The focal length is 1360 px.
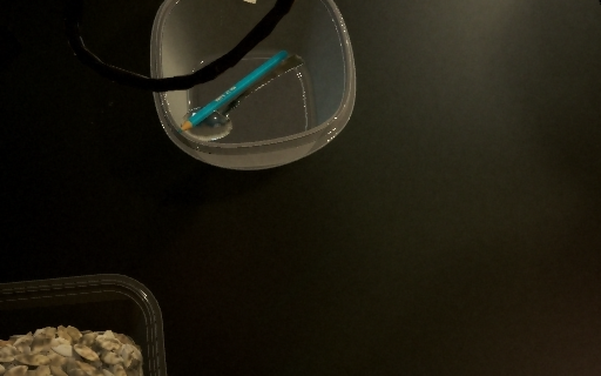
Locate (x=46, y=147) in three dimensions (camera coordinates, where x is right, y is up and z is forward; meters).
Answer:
(-0.212, 0.034, 1.137)

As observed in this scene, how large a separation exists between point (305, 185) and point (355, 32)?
152 mm

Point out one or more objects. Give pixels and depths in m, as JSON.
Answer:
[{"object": "blue coloured pencil", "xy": [224, 95], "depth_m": 1.089}, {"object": "metal spoon", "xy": [208, 132], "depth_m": 1.090}, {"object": "pumpkin seed", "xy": [107, 360], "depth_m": 1.031}]

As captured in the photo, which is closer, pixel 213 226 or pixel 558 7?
pixel 213 226

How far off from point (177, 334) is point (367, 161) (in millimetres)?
217

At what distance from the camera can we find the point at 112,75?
80.7 cm

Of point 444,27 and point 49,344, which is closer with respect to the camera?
point 49,344

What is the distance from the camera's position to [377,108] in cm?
116.6

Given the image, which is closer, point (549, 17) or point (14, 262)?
point (14, 262)

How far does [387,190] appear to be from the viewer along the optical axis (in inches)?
44.78

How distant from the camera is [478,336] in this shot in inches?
43.04

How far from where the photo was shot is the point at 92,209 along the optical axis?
111.8 cm

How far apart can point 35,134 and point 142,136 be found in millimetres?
89

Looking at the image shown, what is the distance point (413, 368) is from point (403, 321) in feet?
0.13

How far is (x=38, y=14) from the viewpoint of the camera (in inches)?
46.63

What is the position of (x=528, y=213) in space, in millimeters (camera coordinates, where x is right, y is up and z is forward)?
(190, -21, 1136)

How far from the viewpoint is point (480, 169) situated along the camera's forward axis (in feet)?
3.77

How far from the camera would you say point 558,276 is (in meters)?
1.12
